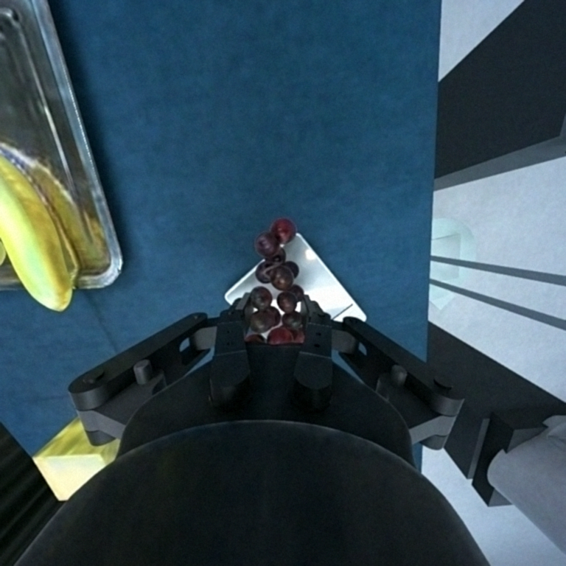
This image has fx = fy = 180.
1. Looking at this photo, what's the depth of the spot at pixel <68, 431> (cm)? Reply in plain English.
The camera is separated from the spot at pixel <68, 431> by 20.4 centimeters.
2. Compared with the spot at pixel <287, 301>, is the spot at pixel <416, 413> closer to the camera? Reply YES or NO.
YES
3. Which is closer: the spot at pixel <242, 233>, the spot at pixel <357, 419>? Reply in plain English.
Weighing the spot at pixel <242, 233> against the spot at pixel <357, 419> for camera distance, the nearer is the spot at pixel <357, 419>.
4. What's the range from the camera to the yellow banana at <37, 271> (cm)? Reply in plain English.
The yellow banana at <37, 271> sits 15.6 centimeters from the camera.
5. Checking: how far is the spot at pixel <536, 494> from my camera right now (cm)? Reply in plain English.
The spot at pixel <536, 494> is at a depth of 22.1 centimeters.
